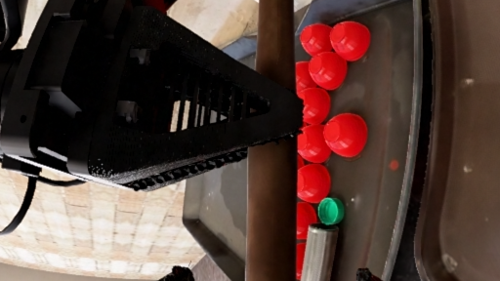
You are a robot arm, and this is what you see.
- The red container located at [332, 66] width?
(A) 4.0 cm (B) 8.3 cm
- (A)
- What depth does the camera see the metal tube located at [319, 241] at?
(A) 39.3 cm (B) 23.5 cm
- (B)
